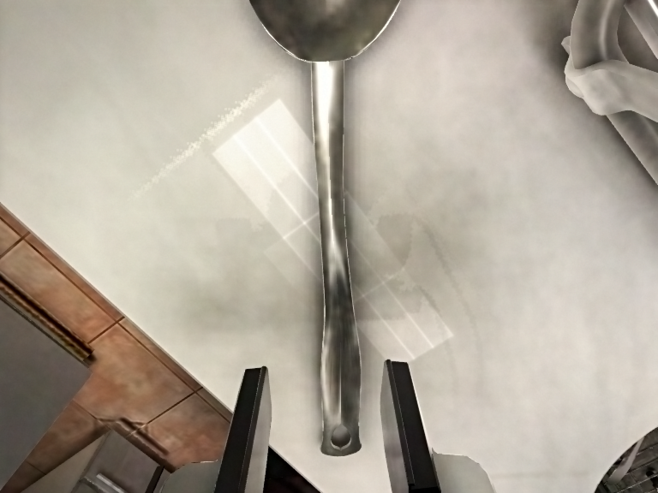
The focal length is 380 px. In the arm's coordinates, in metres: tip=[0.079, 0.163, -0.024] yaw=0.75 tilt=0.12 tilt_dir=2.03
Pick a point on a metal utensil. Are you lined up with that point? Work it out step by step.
Metal utensil: pixel (307, 29)
Spot straight below the gripper: (326, 337)
Error right in the image ≈ -0.005 m
Error up in the image ≈ 0.100 m
Image right, in the arm's axes = (cos(yaw), sin(yaw)) = (cos(0.75), sin(0.75)) = (0.732, 0.682)
Image up, in the arm's axes = (-sin(yaw), cos(yaw)) = (-0.682, 0.732)
Move = error right × image right + error up × image up = -0.005 × (0.732, 0.682) + 0.100 × (-0.682, 0.732) = (-0.072, 0.070) m
Target = tip + move = (0.079, 0.163) + (-0.072, 0.070) = (0.007, 0.233) m
Distance to move = √((-0.072)² + 0.070²) = 0.100 m
Lined up (within 0.02 m)? 0.100 ≥ 0.02, so no
